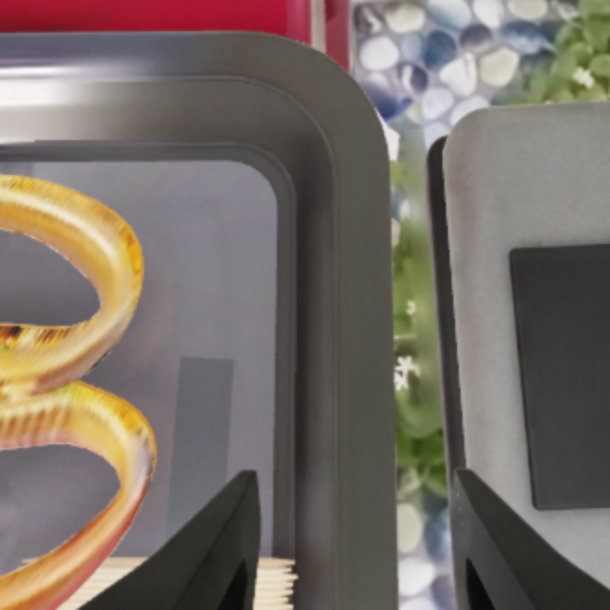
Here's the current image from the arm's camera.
The orange handled scissors lies roughly 7.8 cm from the fingertips.
